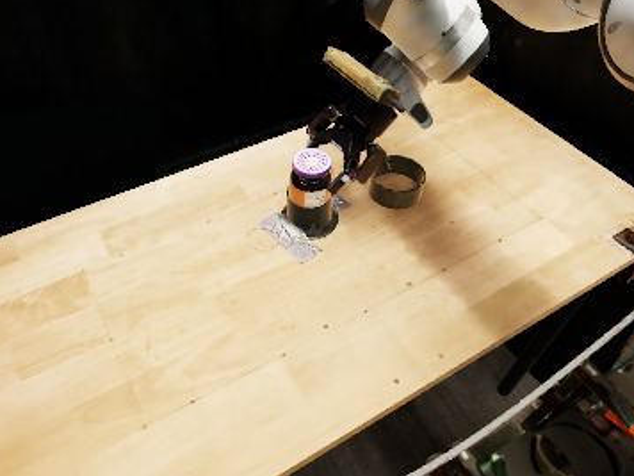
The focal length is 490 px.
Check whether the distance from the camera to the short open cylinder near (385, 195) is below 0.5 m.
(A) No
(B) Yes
A
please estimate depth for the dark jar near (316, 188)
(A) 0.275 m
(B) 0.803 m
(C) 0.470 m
B
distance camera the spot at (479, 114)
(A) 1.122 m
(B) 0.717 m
A
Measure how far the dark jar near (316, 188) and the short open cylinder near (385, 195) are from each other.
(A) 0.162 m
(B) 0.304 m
A
